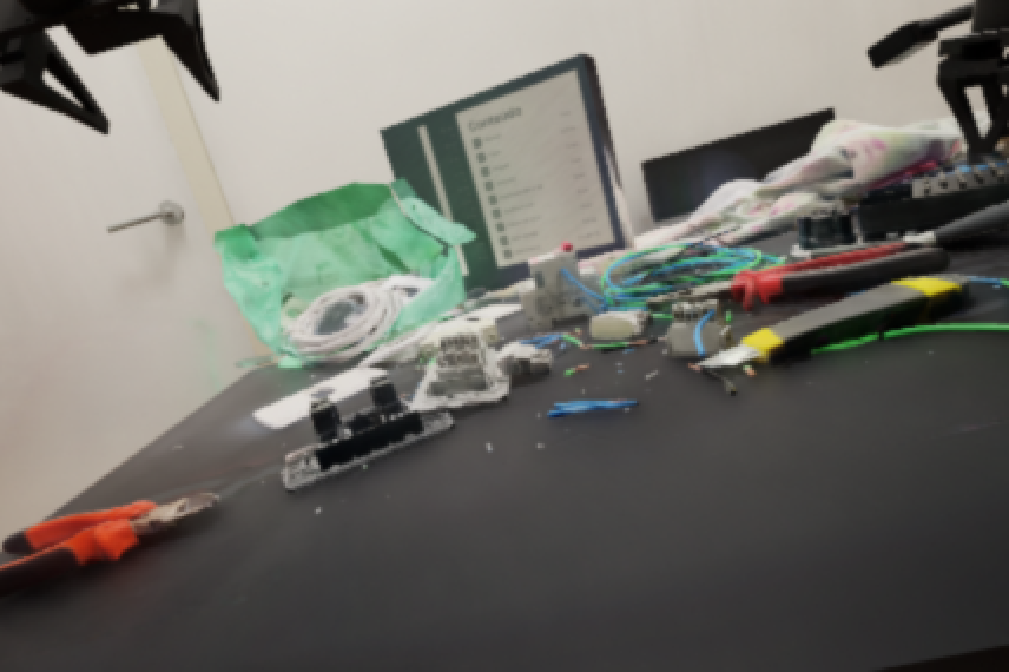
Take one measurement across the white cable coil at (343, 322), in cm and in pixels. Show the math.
Real span ≈ 14.6 cm
Edge pixels: (297, 349), (400, 290)
Span in the image = √((400 - 297)² + (349 - 290)²) = 119 px
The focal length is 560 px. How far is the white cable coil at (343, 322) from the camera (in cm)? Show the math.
Depth = focal length · real span / span in the image = 560 · 14.6 / 119 = 68.7 cm
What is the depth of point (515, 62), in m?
1.067
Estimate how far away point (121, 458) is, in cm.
129.6
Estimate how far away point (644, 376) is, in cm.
37.0
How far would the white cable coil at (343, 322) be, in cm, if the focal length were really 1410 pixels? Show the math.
Depth = focal length · real span / span in the image = 1410 · 14.6 / 119 = 173.0 cm
